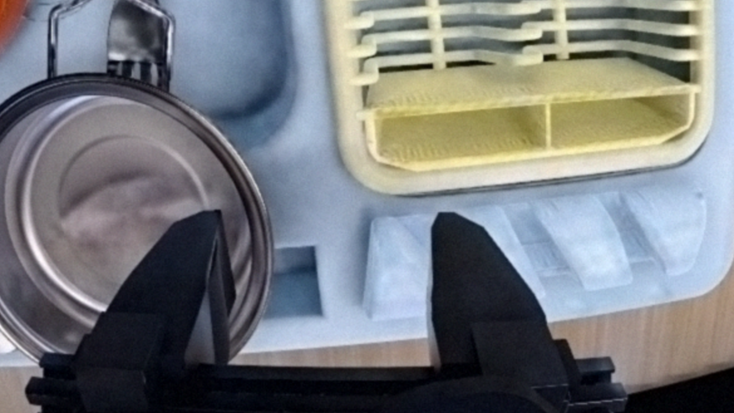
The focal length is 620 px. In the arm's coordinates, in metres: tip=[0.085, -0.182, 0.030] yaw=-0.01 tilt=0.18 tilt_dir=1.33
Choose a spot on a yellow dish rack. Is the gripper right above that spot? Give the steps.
Yellow dish rack: pixel (533, 136)
Going straight down, the gripper lands at: (328, 179)
Error right in the image ≈ 0.068 m
Error up in the image ≈ 0.013 m
Image right, in the arm's axes = (cos(yaw), sin(yaw)) = (cos(-0.01), sin(-0.01)) = (1.000, -0.010)
Image up, in the arm's axes = (-sin(yaw), cos(yaw)) = (0.010, 1.000)
Move = error right × image right + error up × image up = 0.068 × (1.000, -0.010) + 0.013 × (0.010, 1.000) = (0.068, 0.012) m
Target = tip + move = (0.085, -0.182) + (0.068, 0.012) = (0.153, -0.170) m
Distance to move = √(0.068² + 0.012²) = 0.069 m
Lined up (within 0.02 m)? 0.069 ≥ 0.02, so no
